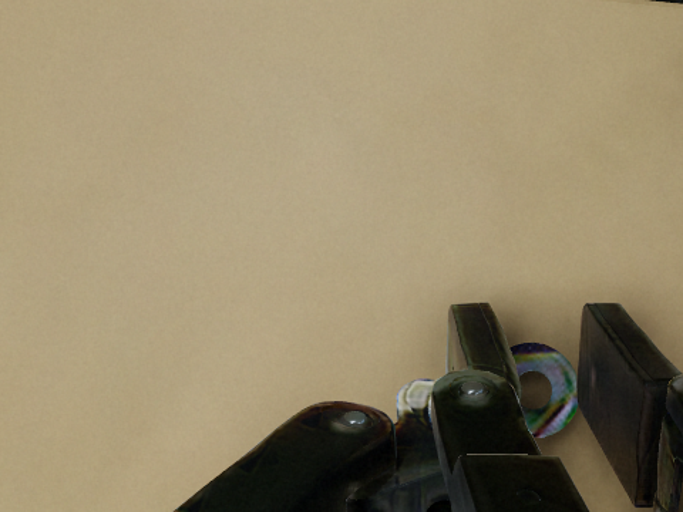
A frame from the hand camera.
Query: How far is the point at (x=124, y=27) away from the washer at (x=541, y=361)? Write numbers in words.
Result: one hundred nineteen millimetres
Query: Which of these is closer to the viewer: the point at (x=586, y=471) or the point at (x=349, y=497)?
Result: the point at (x=349, y=497)
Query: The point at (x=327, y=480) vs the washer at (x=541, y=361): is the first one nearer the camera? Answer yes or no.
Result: yes
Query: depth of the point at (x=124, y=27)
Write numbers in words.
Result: two hundred one millimetres
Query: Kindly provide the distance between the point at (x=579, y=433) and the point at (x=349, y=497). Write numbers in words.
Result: seventy-one millimetres
